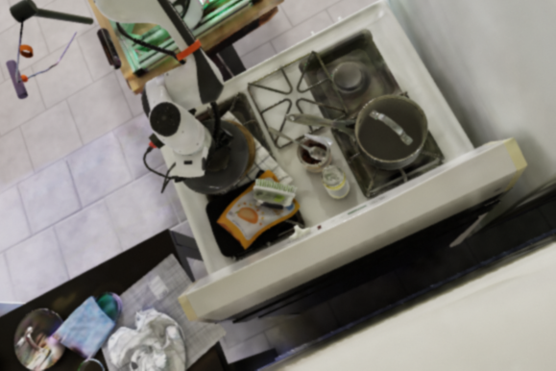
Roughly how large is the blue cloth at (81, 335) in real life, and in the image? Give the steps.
Actual size ≈ 15.4 cm
Opposite edges: (70, 349), (102, 311)
Size in the image = √((102 - 70)² + (349 - 311)²) = 50 px
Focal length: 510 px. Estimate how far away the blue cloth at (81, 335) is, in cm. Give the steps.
Depth = focal length · actual size / size in the image = 510 · 15.4 / 50 = 157.1 cm
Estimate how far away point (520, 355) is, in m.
0.163
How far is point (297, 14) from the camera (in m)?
2.510
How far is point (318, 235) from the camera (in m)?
1.062
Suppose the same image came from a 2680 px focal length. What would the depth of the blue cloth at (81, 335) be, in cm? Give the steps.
Depth = focal length · actual size / size in the image = 2680 · 15.4 / 50 = 825.4 cm
